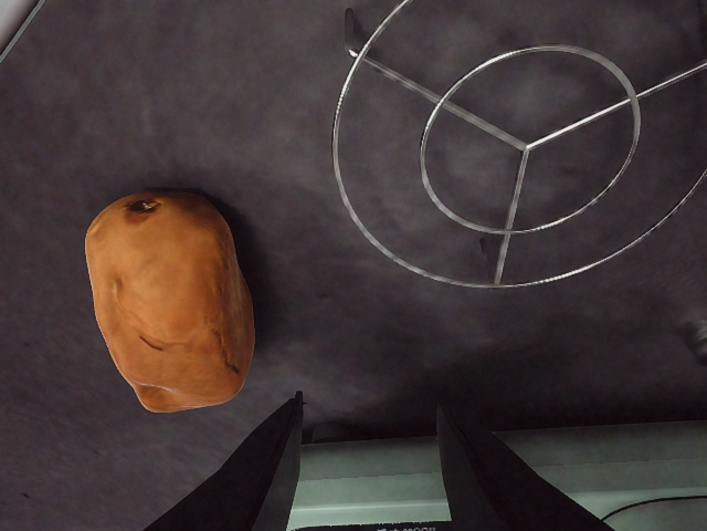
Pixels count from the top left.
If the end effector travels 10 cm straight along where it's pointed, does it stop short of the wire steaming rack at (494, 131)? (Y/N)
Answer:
N
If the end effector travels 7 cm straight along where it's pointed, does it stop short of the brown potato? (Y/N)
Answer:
N
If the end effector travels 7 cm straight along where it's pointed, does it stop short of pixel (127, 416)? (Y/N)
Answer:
Y
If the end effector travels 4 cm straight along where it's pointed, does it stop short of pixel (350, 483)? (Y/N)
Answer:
Y
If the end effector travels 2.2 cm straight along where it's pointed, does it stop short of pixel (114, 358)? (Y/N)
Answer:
Y
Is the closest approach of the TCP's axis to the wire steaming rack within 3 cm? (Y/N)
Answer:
N
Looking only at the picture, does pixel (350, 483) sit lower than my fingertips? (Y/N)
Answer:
Y
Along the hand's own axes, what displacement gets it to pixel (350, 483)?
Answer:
left: 0.6 cm, down: 11.6 cm, forward: 7.8 cm
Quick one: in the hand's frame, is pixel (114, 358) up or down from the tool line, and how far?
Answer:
down: 2.0 cm
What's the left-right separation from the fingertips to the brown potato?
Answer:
left: 5.9 cm
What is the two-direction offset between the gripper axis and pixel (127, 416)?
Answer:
left: 13.0 cm, down: 11.9 cm
